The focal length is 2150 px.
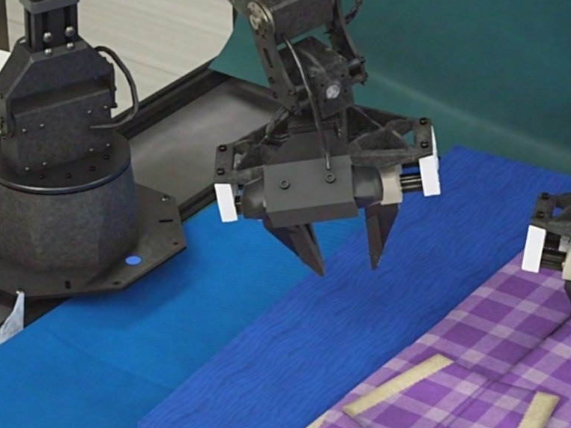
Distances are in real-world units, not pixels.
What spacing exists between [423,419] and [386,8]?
672 millimetres

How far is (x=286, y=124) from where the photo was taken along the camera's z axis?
1.481m

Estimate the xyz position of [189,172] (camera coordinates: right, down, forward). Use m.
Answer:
(-0.091, -0.039, 2.025)

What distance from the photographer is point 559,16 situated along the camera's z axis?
6.389 feet

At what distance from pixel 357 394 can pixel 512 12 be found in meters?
0.577

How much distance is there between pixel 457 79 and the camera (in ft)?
6.696

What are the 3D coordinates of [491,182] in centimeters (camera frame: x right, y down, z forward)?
(17.2, -2.6, 180.3)

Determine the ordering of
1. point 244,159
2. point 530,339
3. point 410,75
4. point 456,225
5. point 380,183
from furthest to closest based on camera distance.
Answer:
point 410,75, point 456,225, point 530,339, point 244,159, point 380,183

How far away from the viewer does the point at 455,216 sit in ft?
5.756

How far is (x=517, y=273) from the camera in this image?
165.9cm

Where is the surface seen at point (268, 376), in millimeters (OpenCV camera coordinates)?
(-12, 118, 1555)

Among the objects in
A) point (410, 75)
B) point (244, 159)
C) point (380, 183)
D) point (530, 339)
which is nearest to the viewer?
point (380, 183)

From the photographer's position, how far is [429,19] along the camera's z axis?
2038 mm

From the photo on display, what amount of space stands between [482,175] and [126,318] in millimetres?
323

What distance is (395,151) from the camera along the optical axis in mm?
1440

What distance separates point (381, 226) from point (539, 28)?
0.545 meters

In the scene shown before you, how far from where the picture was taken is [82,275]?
70.68 inches

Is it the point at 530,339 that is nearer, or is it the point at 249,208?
the point at 249,208

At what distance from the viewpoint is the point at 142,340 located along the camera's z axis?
1.770m

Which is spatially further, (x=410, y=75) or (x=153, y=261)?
(x=410, y=75)

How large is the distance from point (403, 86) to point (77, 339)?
477mm

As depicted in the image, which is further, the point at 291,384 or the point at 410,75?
the point at 410,75

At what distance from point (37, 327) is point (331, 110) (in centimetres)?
44.5
